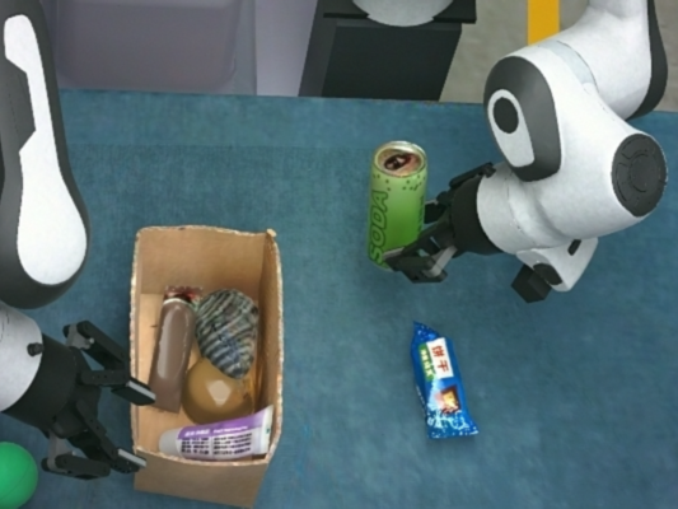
Prompt: Depth to the green drink can at (x=401, y=159), please.
Response: 203 centimeters.

Prompt: Give the depth of the blue cookie packet at (x=426, y=349) relative to the camera.
Response: 215 centimeters.

Prompt: As seen in the photo, which lies farther from the camera: the green ball at (x=12, y=465) or the point at (x=364, y=83)?
Response: The point at (x=364, y=83).

Prompt: i need the depth for the point at (x=597, y=169)
Response: 180 centimeters.

